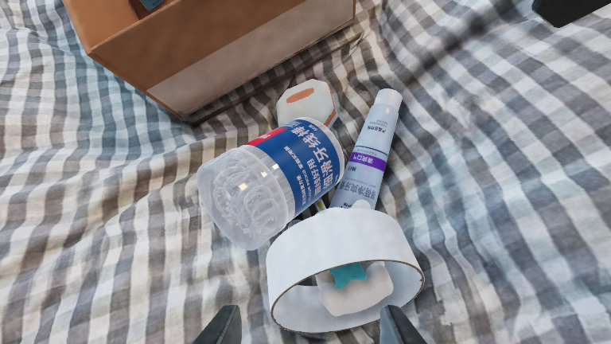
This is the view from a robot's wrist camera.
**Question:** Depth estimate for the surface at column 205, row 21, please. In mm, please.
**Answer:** about 201 millimeters

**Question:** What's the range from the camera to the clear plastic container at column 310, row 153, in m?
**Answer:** about 0.200 meters

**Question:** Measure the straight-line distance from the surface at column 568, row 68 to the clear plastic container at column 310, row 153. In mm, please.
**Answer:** about 155 millimeters

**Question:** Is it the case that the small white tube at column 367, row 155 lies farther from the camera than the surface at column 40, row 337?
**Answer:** yes

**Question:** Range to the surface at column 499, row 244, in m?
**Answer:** about 0.160 meters

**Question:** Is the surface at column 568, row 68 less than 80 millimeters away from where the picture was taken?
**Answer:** no

